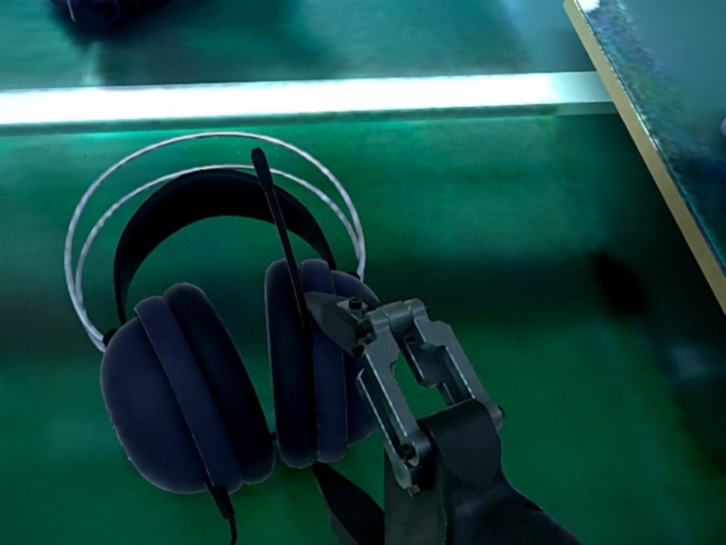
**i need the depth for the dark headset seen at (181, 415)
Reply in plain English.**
Roughly 0.28 m.

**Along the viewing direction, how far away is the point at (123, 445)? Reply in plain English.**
The depth is 0.30 m.

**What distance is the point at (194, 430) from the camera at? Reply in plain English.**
Roughly 0.28 m from the viewpoint.

